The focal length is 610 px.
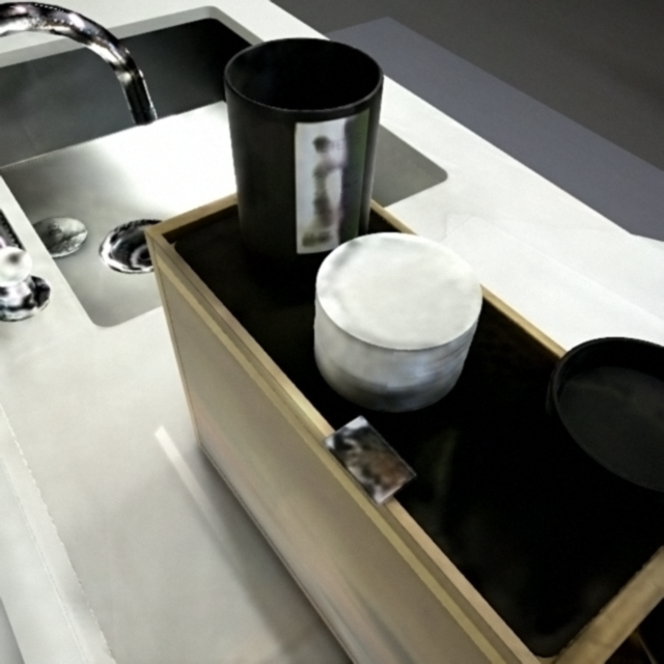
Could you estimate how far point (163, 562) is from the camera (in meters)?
0.393

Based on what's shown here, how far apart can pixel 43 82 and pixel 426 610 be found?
0.946 m

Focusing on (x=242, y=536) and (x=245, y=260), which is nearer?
(x=245, y=260)

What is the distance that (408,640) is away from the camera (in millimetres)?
256

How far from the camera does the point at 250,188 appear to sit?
26.5 cm

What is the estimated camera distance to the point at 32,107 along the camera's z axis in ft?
3.009

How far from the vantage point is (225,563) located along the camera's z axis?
0.394 meters

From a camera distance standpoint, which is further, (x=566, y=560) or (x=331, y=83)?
(x=331, y=83)

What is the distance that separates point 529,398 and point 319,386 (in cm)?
8.6

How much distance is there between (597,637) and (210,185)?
0.862m

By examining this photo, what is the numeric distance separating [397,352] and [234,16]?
90.2 cm

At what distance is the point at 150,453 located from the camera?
17.50 inches

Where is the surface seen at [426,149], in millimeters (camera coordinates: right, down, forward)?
(111, -214, 720)

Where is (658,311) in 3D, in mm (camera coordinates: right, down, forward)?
(295, -18, 556)

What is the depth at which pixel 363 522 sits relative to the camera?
0.234 meters

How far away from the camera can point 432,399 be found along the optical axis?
0.242 meters

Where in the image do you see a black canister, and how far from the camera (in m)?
(280, 150), 0.242 m

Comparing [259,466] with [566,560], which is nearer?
[566,560]
